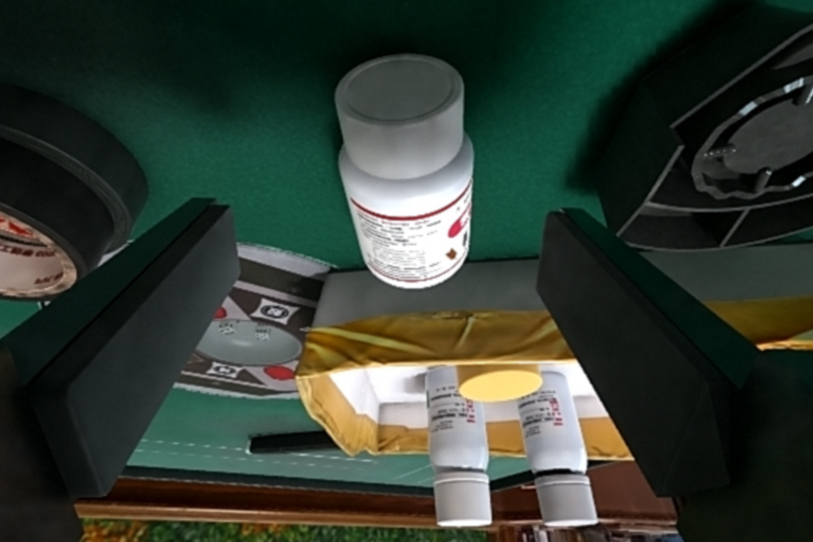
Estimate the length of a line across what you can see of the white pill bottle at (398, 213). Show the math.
Physical span ≈ 3.3 cm
Edge pixels: (353, 218), (471, 205)
Span in pixels = √((471 - 353)² + (218 - 205)²) = 119 px
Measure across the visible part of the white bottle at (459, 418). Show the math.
Physical span ≈ 3.4 cm
Edge pixels: (426, 420), (484, 417)
Span in pixels = √((484 - 426)² + (420 - 417)²) = 58 px
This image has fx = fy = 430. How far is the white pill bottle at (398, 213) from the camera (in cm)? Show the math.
Distance from the camera = focal length · physical span / span in pixels = 430 · 3.3 / 119 = 11.9 cm
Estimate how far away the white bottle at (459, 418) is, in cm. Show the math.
Distance from the camera = focal length · physical span / span in pixels = 430 · 3.4 / 58 = 25.2 cm
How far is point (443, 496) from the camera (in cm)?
22.7
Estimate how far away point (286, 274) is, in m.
0.191
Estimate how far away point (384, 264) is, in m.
0.126
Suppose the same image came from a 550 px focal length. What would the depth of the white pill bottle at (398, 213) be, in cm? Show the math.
Distance from the camera = focal length · physical span / span in pixels = 550 · 3.3 / 119 = 15.3 cm
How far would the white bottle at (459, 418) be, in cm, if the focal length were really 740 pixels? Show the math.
Distance from the camera = focal length · physical span / span in pixels = 740 · 3.4 / 58 = 43.4 cm
